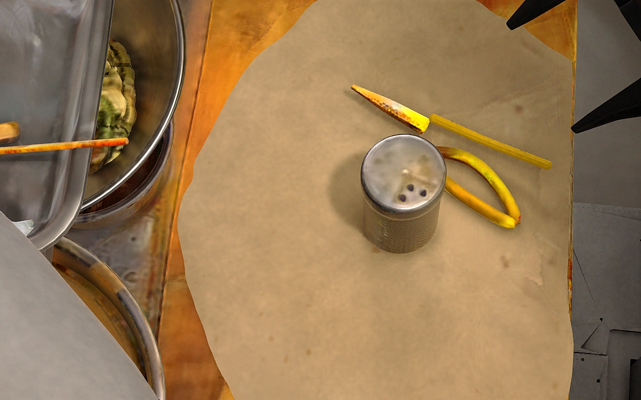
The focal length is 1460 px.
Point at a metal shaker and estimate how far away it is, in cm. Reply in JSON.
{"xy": [407, 193], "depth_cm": 110.7}
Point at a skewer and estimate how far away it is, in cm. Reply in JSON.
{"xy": [113, 141], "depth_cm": 78.5}
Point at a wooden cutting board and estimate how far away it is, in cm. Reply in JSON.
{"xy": [231, 48], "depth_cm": 127.2}
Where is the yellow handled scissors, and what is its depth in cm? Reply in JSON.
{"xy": [507, 221], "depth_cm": 120.7}
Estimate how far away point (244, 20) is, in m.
1.280
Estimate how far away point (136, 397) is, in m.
0.472
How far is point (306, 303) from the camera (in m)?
1.198
